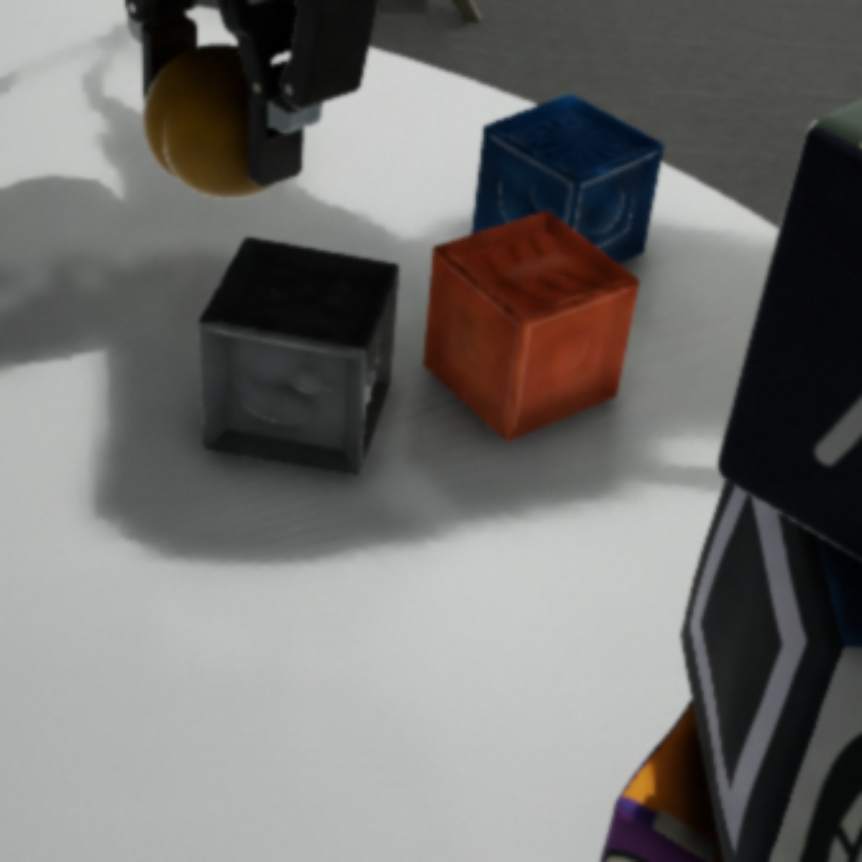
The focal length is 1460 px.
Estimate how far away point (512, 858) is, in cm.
38.9
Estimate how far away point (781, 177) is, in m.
2.307
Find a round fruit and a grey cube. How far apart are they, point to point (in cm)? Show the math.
Round fruit: at (190, 141), depth: about 53.9 cm
Grey cube: at (280, 382), depth: about 48.3 cm
Gap across the image: about 10.0 cm
Depth gap = 53.9 - 48.3 = 5.6 cm
Distance = sqrt(gap across the image^2 + depth gap^2) = sqrt(10.0^2 + 5.6^2) = 11.5 cm
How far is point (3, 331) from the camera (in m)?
0.536
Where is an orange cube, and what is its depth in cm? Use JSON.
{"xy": [548, 308], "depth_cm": 50.0}
